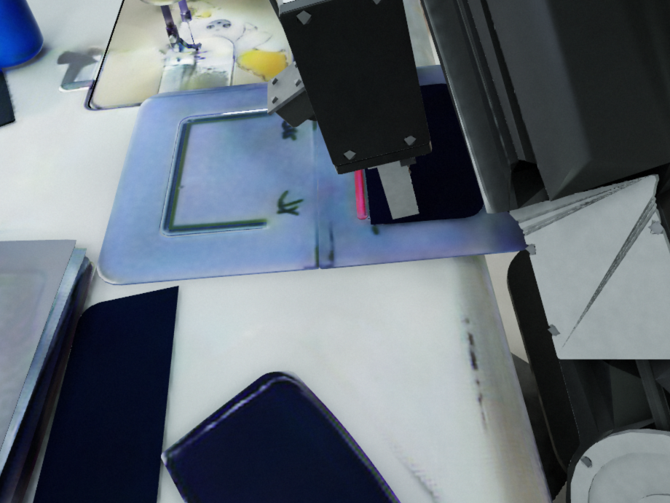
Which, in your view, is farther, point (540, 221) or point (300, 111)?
point (300, 111)

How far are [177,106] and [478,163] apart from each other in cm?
40.3

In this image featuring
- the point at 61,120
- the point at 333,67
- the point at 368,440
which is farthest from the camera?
the point at 61,120

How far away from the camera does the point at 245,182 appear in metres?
0.46

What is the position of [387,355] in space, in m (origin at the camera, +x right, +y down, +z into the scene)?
(0.029, 0.058, 0.362)

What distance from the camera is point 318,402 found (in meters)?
0.34

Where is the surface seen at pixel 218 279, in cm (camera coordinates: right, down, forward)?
(-7.4, 1.8, 40.9)

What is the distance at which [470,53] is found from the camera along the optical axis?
0.17 meters

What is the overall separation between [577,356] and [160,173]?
1.186ft

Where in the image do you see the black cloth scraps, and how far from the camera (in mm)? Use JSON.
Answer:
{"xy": [0, 111], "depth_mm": 549}

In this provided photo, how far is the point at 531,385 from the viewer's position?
1.00 m

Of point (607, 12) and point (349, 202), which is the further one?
point (349, 202)

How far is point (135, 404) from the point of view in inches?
13.92

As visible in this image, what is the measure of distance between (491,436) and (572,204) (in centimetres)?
18.4

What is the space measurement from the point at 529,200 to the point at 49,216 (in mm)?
388

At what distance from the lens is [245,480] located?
0.32 m

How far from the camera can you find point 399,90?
255 mm

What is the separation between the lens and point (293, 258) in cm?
41.1
